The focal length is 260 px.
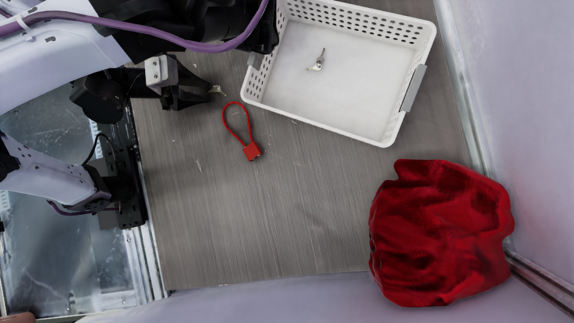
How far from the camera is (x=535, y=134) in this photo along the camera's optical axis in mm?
357

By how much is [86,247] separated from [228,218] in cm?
42.2

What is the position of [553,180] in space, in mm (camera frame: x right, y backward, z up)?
(355, -343, -25)

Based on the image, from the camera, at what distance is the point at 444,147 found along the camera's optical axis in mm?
481

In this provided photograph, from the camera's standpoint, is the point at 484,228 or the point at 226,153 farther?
the point at 226,153

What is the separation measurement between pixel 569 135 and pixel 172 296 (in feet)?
2.549

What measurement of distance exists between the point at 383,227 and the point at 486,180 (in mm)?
197

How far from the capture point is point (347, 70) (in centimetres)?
51.8

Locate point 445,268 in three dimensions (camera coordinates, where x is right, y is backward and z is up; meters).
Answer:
(0.229, -0.370, -0.155)

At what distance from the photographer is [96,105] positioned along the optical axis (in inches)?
16.26

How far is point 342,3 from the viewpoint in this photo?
44.0 cm

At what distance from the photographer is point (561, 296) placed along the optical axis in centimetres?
33.0

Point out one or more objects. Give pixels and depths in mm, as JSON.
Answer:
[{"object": "red cloth", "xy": [421, 211], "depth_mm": 405}, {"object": "white plastic basket", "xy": [353, 100], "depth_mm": 516}, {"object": "red cable lock", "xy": [251, 150], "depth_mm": 549}]

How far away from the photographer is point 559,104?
1.006 feet

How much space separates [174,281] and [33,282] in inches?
18.03

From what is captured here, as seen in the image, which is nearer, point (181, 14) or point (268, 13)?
point (181, 14)

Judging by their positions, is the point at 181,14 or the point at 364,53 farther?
the point at 364,53

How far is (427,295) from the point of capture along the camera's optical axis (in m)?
0.375
